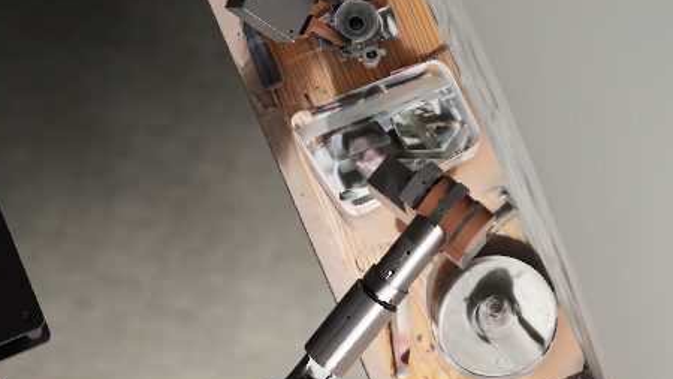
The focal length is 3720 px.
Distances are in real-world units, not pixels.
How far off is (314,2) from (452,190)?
1.263 feet

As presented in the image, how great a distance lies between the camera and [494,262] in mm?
4435

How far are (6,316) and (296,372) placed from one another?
600mm

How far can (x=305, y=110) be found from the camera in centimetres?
446.3

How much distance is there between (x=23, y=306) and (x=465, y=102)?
64.4cm

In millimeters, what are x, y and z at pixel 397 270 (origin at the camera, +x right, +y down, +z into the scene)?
(68, 90, 4157)

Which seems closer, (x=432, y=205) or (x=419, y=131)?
(x=432, y=205)

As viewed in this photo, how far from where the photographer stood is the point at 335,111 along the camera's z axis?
4509 millimetres

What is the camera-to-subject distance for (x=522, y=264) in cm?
443.1

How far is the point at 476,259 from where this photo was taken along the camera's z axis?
14.544 ft

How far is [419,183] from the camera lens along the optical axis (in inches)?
162.84

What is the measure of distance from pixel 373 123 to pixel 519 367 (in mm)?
346

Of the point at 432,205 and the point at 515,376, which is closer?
the point at 432,205

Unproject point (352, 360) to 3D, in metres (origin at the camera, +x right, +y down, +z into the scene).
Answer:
(0.018, 0.192, 4.190)

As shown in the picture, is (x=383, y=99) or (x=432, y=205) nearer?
(x=432, y=205)

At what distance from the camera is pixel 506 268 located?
443.4cm

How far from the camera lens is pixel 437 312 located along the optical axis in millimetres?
4421

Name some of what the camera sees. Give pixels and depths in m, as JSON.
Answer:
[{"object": "black handled screwdriver", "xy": [260, 53], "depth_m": 4.504}]
